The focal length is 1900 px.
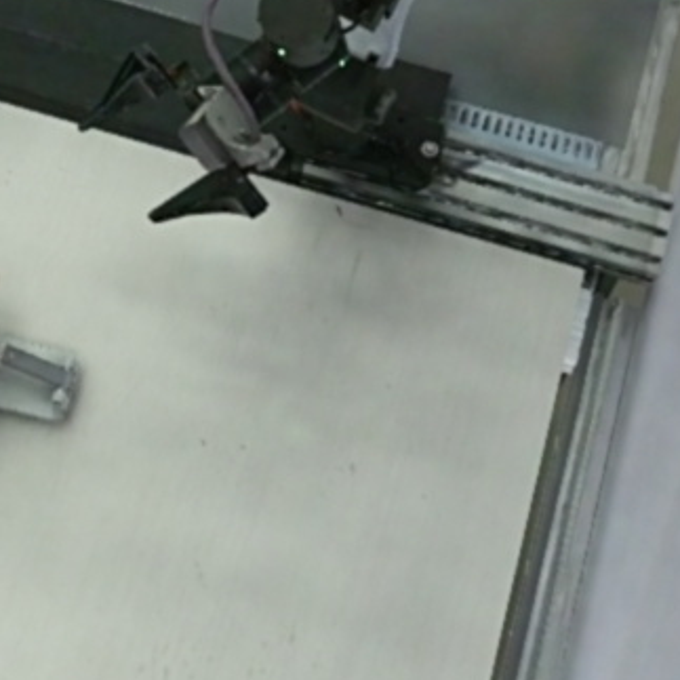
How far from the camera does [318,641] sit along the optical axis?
5.399 feet

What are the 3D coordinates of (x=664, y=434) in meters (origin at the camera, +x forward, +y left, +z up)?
(1.525, -0.253, -0.073)

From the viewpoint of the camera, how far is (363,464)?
1711 millimetres

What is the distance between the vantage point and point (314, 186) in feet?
6.05

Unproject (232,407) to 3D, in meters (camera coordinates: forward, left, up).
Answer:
(1.720, 0.097, -0.060)

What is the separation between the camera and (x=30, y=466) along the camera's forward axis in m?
1.68

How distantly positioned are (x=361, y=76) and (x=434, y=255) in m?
0.21

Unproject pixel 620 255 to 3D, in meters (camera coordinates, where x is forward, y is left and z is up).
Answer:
(1.821, -0.264, 0.081)

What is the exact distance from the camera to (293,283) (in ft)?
5.82

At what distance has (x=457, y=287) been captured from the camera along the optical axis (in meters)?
1.79

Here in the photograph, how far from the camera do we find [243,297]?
1763mm

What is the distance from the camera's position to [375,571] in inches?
65.92

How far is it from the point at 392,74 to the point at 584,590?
1.709ft

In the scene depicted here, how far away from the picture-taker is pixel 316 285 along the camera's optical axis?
5.824ft

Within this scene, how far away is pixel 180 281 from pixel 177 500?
0.693ft

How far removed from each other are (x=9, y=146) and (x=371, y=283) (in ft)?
1.22

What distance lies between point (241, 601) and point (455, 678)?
192mm
